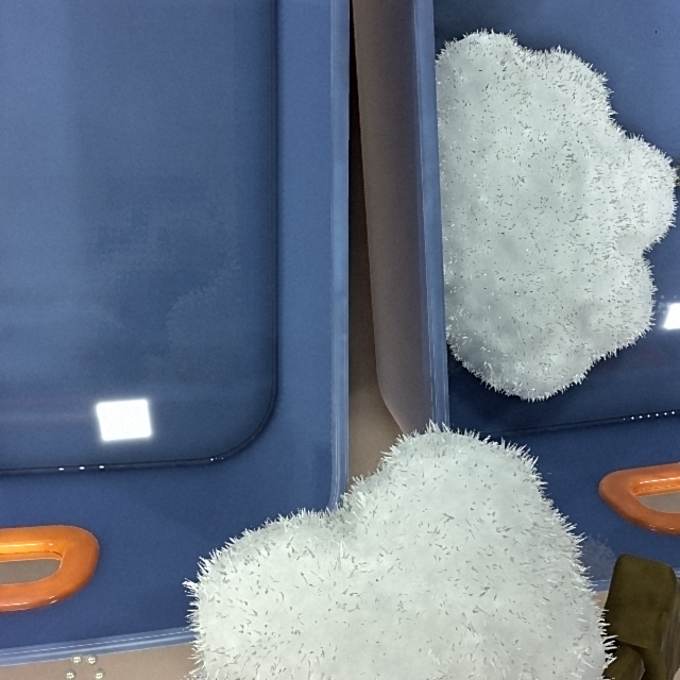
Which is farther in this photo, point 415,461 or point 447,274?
point 447,274

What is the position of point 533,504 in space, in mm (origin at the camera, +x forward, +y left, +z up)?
(111, -28, -24)

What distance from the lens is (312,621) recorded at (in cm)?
10.5

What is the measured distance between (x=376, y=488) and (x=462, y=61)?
5.55 inches

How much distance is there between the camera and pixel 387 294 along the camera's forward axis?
0.220m

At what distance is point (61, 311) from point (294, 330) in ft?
0.241

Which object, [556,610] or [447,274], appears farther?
[447,274]

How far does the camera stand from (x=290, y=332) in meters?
0.217

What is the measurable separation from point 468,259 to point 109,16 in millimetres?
122

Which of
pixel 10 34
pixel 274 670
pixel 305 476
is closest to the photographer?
pixel 274 670

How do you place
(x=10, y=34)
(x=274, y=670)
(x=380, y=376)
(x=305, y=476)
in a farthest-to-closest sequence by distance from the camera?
1. (x=380, y=376)
2. (x=10, y=34)
3. (x=305, y=476)
4. (x=274, y=670)

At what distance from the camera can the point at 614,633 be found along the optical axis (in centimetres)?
12.2

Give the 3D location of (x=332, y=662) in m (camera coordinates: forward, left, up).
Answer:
(0.104, 0.001, -0.044)

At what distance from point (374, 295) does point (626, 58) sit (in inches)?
4.25

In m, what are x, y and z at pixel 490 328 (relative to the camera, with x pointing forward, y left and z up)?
(0.217, -0.043, 0.003)

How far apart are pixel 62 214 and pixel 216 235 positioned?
45 mm

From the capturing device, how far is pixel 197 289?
0.235 m

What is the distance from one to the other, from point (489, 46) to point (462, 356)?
8.7cm

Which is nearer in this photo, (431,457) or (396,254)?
(431,457)

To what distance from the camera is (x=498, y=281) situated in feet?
0.692

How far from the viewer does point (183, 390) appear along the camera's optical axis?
0.240m

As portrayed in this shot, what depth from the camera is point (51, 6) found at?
212 mm

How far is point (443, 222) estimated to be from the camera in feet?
0.694
